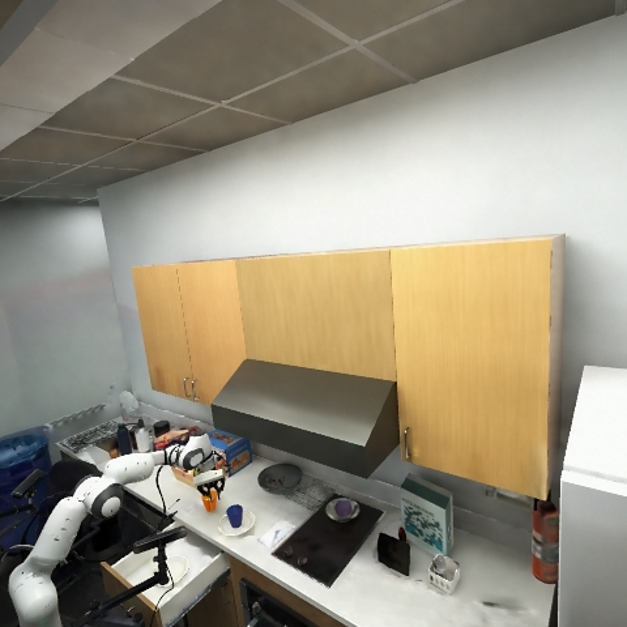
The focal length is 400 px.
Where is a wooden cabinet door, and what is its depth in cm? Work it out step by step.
Location: (166, 295)
Endpoints: (153, 265), (175, 397)
Size in pixels = sqrt((175 - 153)^2 + (397 - 265)^2) = 134 px
Real size ≈ 76.8 cm
Depth = focal length * real size / size in pixels = 400 * 76.8 / 134 = 229.3 cm
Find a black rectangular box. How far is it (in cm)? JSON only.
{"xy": [399, 549], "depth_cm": 157.5}
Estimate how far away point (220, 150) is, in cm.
221.1
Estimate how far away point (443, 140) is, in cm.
148.7
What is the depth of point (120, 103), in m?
1.449
